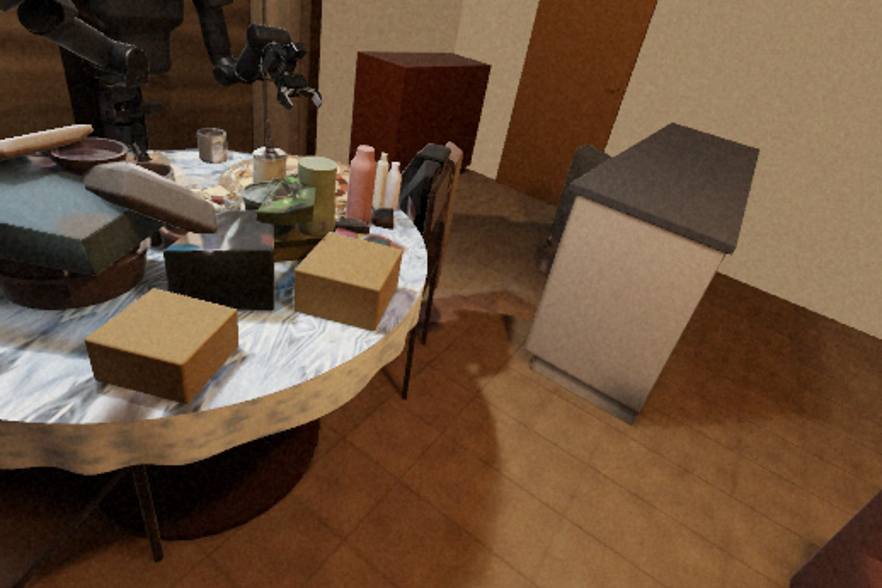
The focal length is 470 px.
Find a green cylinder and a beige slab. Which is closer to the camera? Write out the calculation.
Green cylinder: pixel (324, 178), depth ≈ 109.0 cm
Beige slab: pixel (17, 149), depth ≈ 78.3 cm
Depths: 78.3 < 109.0
Closer to the camera: beige slab
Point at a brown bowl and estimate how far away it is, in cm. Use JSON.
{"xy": [75, 155], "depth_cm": 88.4}
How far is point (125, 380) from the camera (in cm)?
75.0
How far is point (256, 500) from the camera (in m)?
1.379
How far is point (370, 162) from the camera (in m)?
1.291
